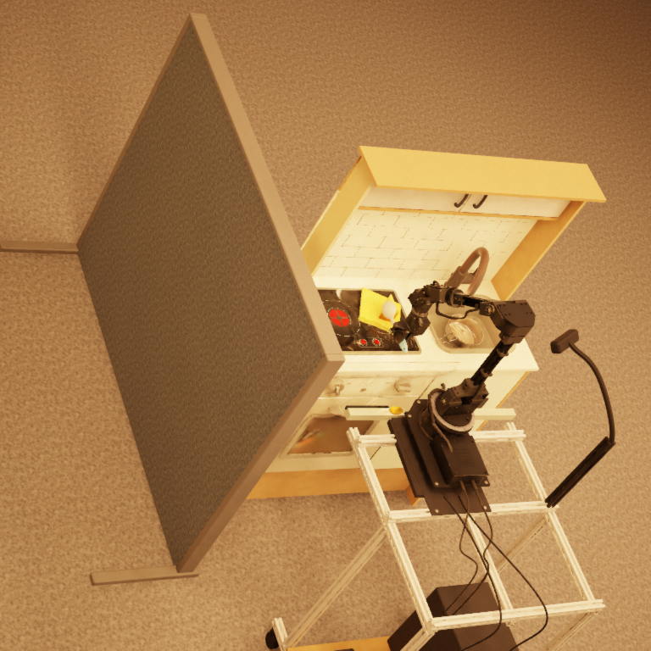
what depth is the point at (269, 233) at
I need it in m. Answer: 3.41m
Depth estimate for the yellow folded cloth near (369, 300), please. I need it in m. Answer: 3.71m
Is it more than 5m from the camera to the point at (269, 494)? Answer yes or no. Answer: No
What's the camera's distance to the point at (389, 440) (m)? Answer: 3.47m
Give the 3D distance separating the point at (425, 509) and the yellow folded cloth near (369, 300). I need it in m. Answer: 0.57m
